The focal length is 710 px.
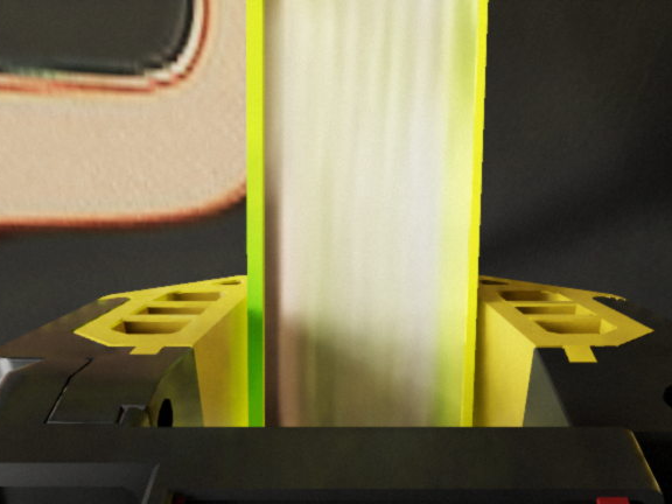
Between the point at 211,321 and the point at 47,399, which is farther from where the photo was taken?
the point at 211,321

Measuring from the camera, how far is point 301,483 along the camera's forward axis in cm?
6.6

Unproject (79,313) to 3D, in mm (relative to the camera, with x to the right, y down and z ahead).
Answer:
(-41, 10, 114)

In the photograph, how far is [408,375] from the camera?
125 mm

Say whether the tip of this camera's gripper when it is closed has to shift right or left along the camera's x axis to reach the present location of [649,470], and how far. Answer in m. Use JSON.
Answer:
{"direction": "right", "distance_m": 0.025}

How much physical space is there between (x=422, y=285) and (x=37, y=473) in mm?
70

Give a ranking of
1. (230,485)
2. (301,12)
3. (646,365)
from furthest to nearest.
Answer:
(301,12) → (646,365) → (230,485)

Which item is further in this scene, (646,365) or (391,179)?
(391,179)

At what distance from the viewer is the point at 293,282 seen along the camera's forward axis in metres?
0.123

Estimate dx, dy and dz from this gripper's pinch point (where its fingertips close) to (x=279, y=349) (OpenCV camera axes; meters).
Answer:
(-0.015, 0.006, -0.033)

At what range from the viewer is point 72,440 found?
0.236 ft

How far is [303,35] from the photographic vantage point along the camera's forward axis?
0.383 ft

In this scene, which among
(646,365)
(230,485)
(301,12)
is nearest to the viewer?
(230,485)

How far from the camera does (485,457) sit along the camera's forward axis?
0.069 metres

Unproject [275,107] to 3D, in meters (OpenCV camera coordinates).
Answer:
(-0.010, -0.024, 0.119)

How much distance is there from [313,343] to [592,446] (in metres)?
0.062

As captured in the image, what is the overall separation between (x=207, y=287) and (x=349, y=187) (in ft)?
0.119

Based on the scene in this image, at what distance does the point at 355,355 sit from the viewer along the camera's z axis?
12.4 centimetres

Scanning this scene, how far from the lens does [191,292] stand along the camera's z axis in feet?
0.439

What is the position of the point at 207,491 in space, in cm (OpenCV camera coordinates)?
(-1.2, 2.2, 6.6)

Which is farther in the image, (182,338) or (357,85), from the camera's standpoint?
(357,85)

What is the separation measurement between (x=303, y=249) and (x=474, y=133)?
0.034 m

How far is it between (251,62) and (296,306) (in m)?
0.041

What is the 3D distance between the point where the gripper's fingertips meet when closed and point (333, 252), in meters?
0.037

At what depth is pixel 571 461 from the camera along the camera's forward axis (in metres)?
0.068

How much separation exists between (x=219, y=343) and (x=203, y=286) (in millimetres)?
30
